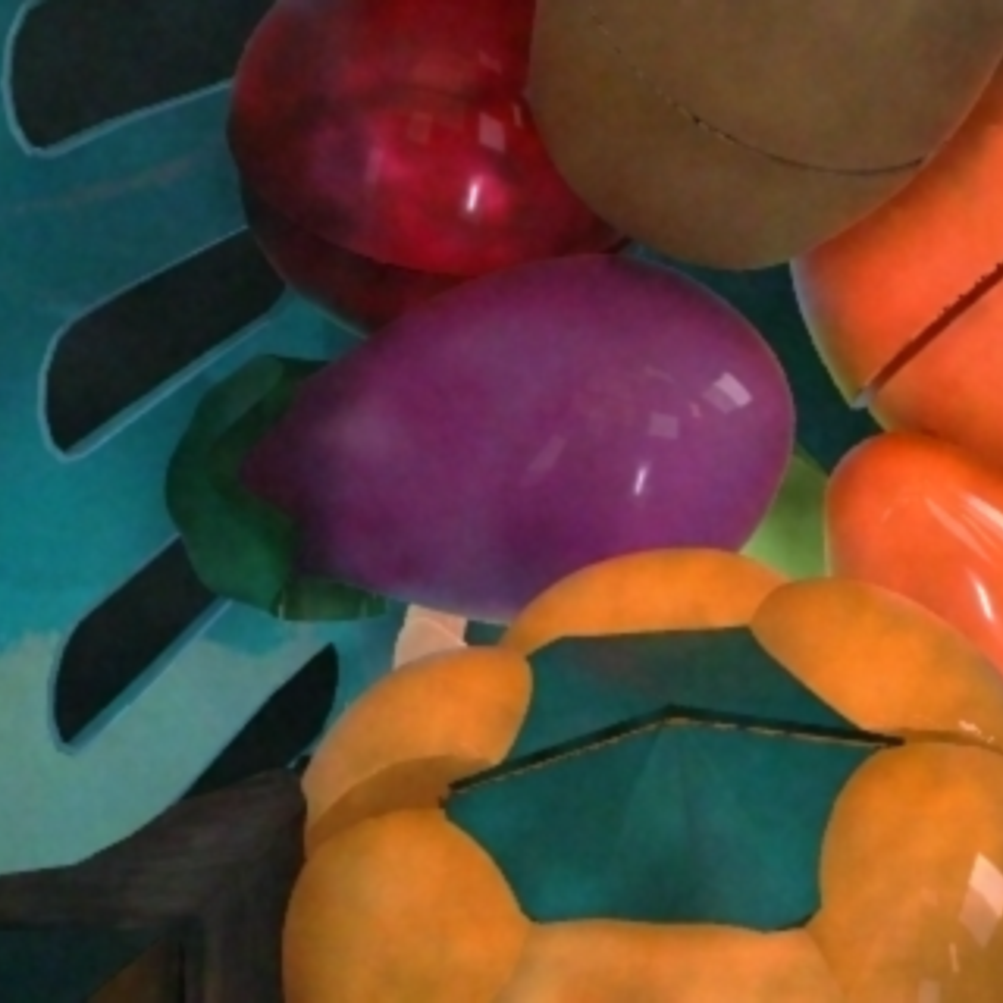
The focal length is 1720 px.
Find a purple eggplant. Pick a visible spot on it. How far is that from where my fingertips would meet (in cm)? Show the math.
Where the fingertips would meet: pixel (672, 830), depth ≈ 11.7 cm
Purple eggplant: pixel (650, 430), depth ≈ 17.3 cm
Ahead = object depth − fingertip depth = 17.3 − 11.7 = 5.6 cm
Right of the fingertips ≈ -0.1 cm
Down from the fingertips ≈ -2.9 cm
Straight-line distance = √(ahead² + right² + down²) = √(5.6² + (-0.1)² + (-2.9)²) = 6.3 cm
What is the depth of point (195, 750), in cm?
21.4
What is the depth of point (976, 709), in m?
0.107
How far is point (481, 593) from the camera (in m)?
0.185
